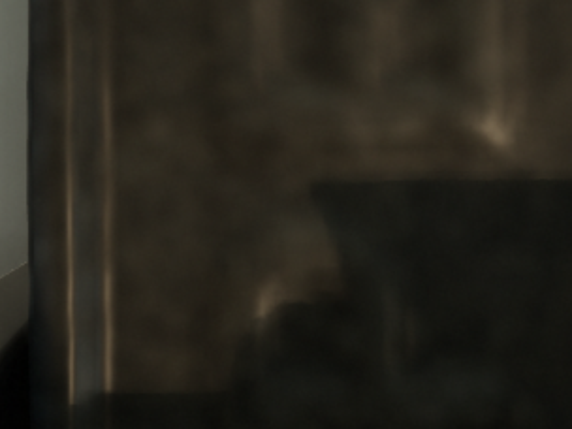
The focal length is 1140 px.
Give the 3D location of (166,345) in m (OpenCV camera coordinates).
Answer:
(-0.009, 0.010, 0.086)

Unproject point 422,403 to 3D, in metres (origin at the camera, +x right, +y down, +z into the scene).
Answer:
(0.010, 0.014, 0.086)

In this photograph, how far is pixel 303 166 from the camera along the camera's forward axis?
3.41 inches

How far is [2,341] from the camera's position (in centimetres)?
8.5

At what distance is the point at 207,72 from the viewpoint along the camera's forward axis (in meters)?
0.09

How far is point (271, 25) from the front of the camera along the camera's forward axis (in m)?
0.09

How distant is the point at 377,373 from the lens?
0.09m

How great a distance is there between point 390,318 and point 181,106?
0.073ft

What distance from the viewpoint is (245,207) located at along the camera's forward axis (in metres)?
0.09

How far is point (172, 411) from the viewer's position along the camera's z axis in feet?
0.28

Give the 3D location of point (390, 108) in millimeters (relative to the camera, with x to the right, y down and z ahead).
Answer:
(8, -8, 86)

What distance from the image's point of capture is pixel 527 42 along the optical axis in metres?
0.09

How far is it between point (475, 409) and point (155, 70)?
0.114 feet

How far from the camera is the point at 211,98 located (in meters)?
0.09

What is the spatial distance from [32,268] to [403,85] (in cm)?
3.1
